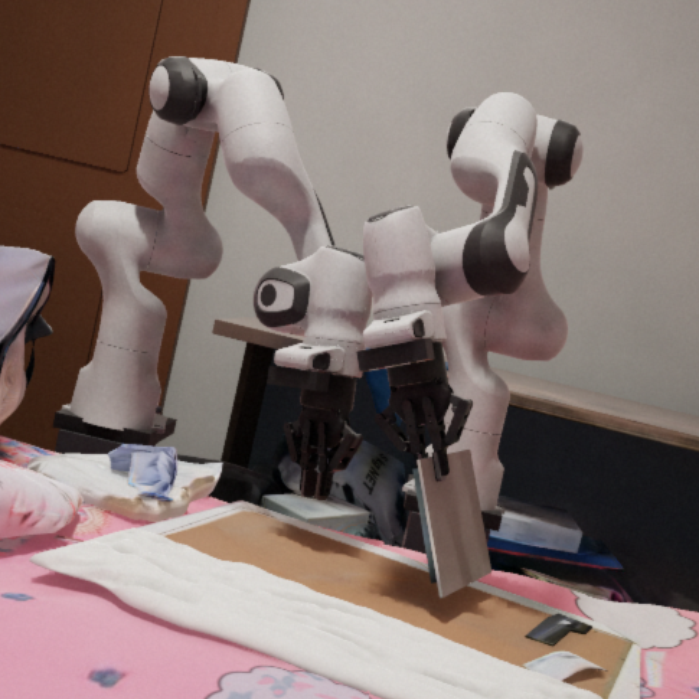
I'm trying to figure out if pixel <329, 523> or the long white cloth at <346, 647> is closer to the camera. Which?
Between pixel <329, 523> and the long white cloth at <346, 647>, the one closer to the camera is the long white cloth at <346, 647>.
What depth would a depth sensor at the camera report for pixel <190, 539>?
The distance between the camera and pixel <190, 539> comes out to 143cm.
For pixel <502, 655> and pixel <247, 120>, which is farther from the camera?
Of pixel <502, 655> and pixel <247, 120>, the more remote from the camera is pixel <247, 120>.
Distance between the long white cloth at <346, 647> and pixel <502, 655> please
Going straight from the long white cloth at <346, 647> to pixel <502, 655> covers 24cm.
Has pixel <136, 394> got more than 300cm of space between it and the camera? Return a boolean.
false
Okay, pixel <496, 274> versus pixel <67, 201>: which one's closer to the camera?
Of pixel <67, 201> and pixel <496, 274>, the one nearer the lens is pixel <496, 274>.
